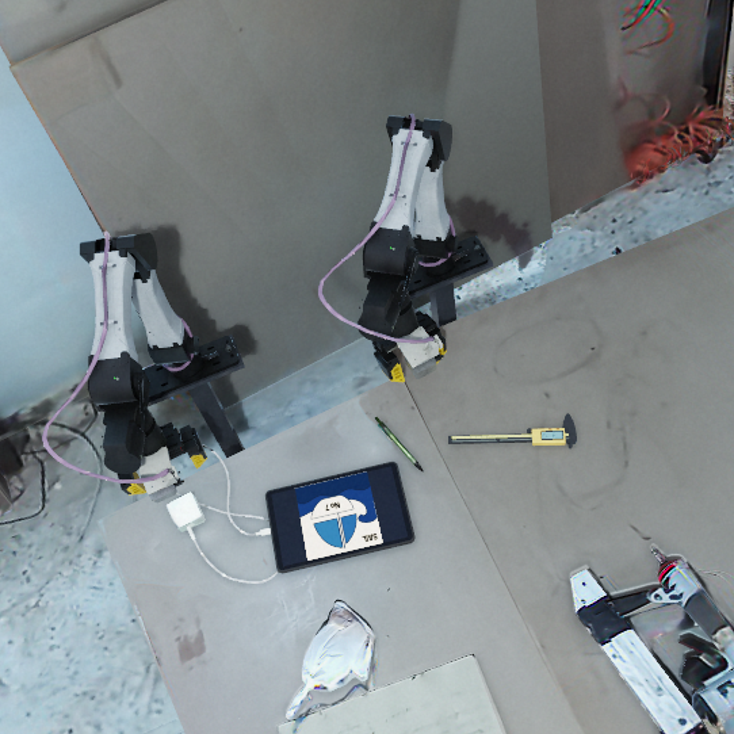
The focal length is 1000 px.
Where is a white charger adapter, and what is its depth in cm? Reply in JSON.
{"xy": [179, 513], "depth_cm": 182.4}
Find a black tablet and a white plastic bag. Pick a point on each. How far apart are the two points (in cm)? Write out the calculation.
Black tablet: at (308, 511), depth ~ 181.0 cm
White plastic bag: at (354, 638), depth ~ 166.7 cm
Offset across the image ~ 21.2 cm
Depth offset = 181.0 - 166.7 = 14.3 cm
Total distance = sqrt(offset across the image**2 + depth offset**2) = sqrt(21.2**2 + 14.3**2) = 25.6 cm
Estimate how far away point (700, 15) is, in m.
2.851
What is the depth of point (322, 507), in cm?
181.1
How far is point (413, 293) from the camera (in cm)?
203.9
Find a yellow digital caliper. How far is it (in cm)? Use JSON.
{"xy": [535, 435], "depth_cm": 183.3}
